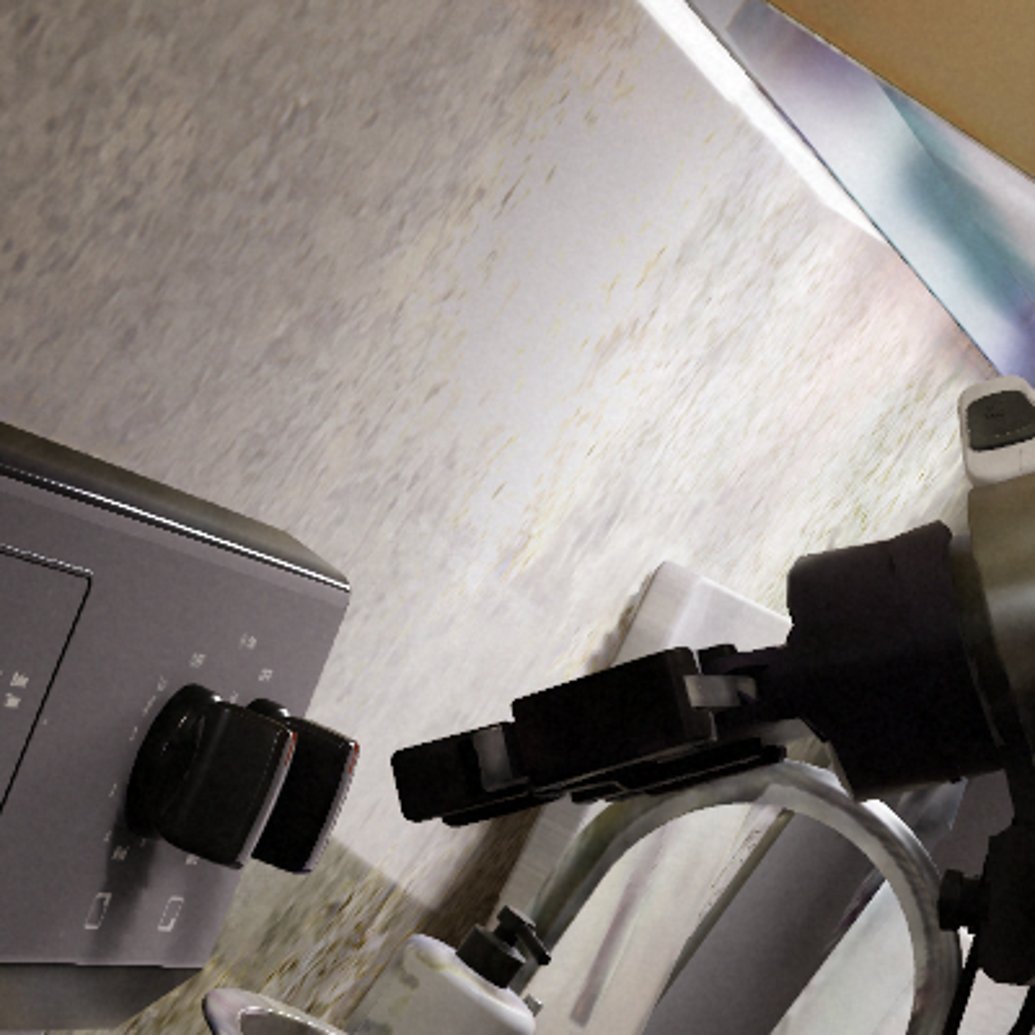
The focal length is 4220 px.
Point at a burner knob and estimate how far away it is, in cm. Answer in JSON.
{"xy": [213, 785], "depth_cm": 128.5}
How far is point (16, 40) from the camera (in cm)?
116.6
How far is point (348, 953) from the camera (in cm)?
217.0
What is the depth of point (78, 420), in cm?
138.5
